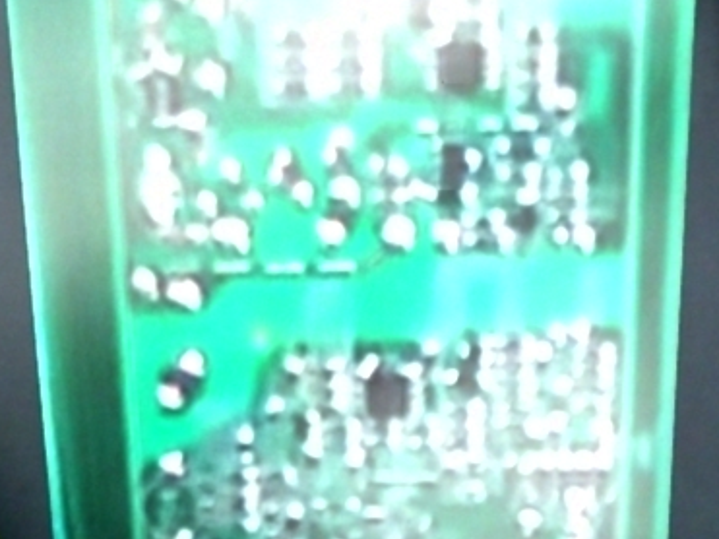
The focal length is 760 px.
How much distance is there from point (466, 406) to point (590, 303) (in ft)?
0.068

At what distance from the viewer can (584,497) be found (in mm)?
99

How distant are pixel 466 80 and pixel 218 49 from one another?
0.031 meters

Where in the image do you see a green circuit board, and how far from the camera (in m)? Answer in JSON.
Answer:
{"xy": [468, 245], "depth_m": 0.098}

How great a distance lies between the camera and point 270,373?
0.324 ft

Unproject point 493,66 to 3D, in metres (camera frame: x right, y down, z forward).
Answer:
(0.016, -0.025, 0.096)

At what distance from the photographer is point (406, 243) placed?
98 millimetres

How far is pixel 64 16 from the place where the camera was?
0.097 m

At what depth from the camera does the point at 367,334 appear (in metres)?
0.098

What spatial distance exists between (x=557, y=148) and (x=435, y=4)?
0.076 ft

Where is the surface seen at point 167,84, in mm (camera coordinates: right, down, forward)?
(-24, -22, 97)

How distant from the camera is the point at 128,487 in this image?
0.327 ft

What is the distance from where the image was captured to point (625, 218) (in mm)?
97

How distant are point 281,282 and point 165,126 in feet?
0.079

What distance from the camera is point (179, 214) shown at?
0.098m
